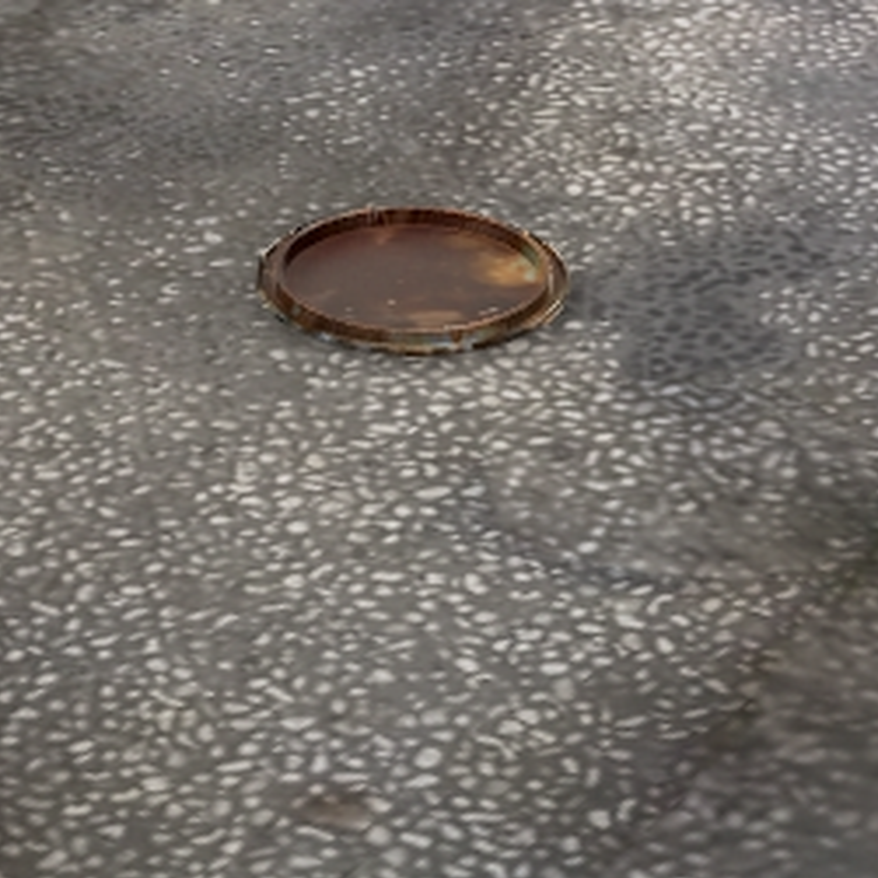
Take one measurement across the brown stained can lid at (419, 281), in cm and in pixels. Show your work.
Actual size ≈ 10.7 cm
Opposite edges: (256, 281), (570, 281)
Size in pixels = 570 - 256 = 314 px
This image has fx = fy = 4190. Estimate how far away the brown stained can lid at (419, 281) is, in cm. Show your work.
Depth = focal length * actual size / size in pixels = 4190 * 10.7 / 314 = 142.8 cm
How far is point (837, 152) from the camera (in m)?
1.514
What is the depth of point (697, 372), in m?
1.378
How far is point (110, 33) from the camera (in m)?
1.624
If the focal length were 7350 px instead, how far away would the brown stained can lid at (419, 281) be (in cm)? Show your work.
Depth = focal length * actual size / size in pixels = 7350 * 10.7 / 314 = 250.5 cm
